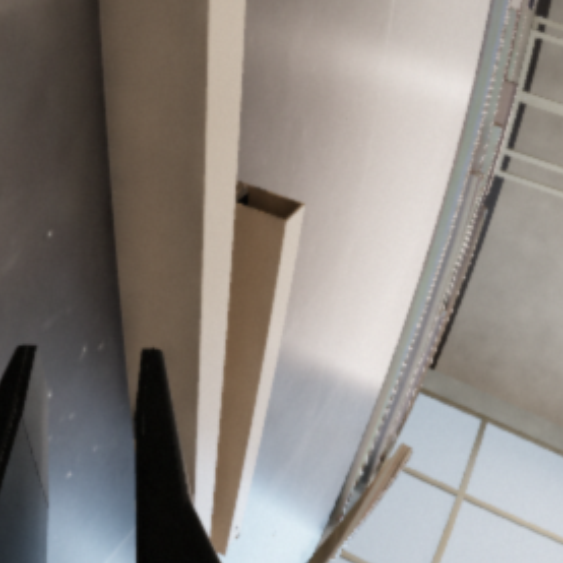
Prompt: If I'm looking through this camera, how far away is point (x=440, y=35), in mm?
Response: ~642 mm

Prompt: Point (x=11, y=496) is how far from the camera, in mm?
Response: ~69 mm

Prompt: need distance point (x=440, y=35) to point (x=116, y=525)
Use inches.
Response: ~23.7 in

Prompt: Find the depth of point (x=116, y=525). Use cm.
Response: ~30.3 cm

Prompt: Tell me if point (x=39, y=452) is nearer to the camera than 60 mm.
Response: no

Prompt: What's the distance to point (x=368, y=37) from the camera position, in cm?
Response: ~39.7 cm

